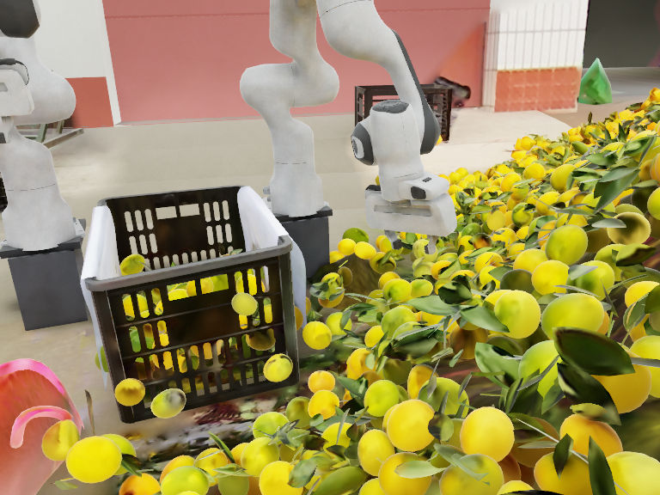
Range to the black crate at pixel (x=210, y=312) (inches)? Answer in JSON.
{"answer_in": 38.0}
Range to the citrus fruit at pixel (x=175, y=400) (inches)? Answer in JSON.
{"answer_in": 35.4}
Range to the spot at pixel (x=313, y=243) (inches)? Answer in JSON.
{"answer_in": 58.7}
Range to the spot at pixel (x=95, y=440) (inches)? Answer in JSON.
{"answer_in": 28.2}
Range to the spot at pixel (x=312, y=13) (inches)? Answer in JSON.
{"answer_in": 48.8}
Range to the spot at pixel (x=370, y=27) (inches)? Answer in JSON.
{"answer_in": 40.9}
checking depth order, the spot at pixel (x=453, y=473) or the spot at pixel (x=334, y=452) nearer the camera? Answer in JSON.
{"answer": "spot at pixel (x=453, y=473)"}
